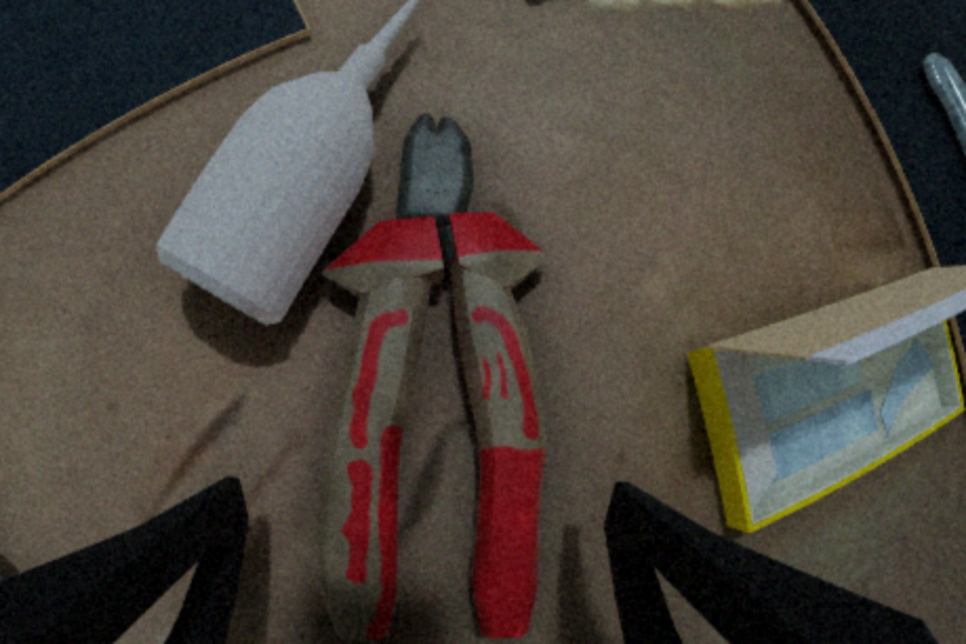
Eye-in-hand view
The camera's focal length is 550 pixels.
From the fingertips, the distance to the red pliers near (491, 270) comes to six centimetres.
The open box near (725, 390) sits nine centimetres from the gripper's fingertips.
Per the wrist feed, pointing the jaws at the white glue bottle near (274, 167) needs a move up.
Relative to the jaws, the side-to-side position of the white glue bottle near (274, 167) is four centimetres to the left.
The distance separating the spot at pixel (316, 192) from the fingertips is eight centimetres.
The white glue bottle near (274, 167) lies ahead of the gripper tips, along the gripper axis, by four centimetres.
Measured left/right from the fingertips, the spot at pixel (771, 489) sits eleven centimetres to the right.
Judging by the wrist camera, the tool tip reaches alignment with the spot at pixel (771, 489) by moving down.
